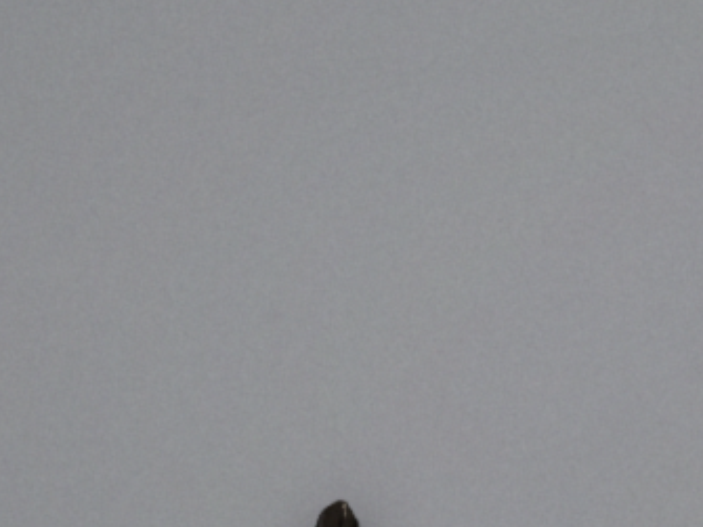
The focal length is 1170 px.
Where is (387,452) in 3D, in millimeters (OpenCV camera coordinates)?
(4, 20, 124)

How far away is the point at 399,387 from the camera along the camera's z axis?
0.13m

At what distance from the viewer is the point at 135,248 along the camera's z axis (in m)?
0.14

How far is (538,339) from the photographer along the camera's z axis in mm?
128

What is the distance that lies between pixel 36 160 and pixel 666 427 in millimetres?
80

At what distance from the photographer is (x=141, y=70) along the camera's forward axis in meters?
0.15

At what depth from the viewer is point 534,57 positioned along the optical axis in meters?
0.15

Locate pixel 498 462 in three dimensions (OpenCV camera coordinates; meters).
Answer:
(0.015, 0.021, 0.122)

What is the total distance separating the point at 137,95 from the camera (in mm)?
149

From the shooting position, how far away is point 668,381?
0.12 m

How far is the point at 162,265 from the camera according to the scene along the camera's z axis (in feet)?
0.45

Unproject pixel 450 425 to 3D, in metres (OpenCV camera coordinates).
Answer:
(0.011, 0.017, 0.124)

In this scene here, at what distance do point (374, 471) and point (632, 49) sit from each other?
63 millimetres

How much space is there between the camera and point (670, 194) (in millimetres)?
135

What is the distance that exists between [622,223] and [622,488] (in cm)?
3.2
